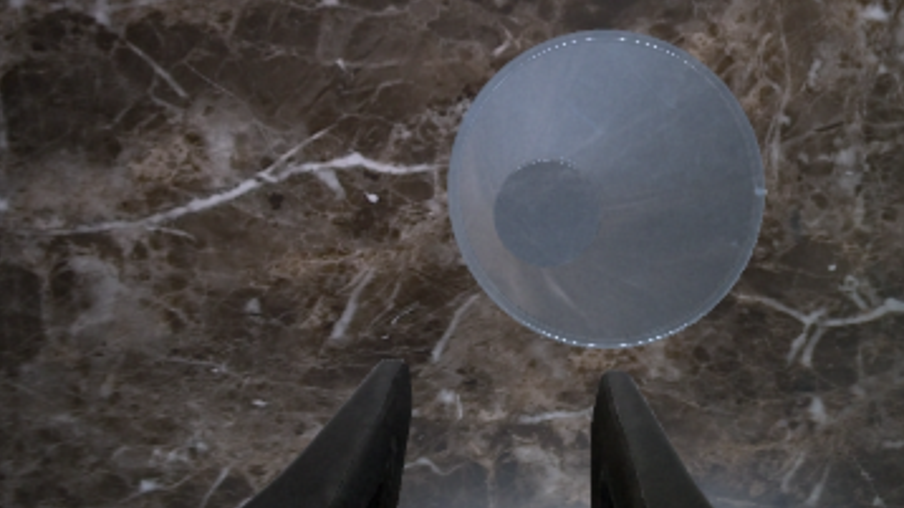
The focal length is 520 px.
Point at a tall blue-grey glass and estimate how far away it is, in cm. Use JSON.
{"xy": [589, 226], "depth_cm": 27.1}
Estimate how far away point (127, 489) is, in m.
0.27
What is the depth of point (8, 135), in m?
0.27
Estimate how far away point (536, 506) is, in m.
0.27
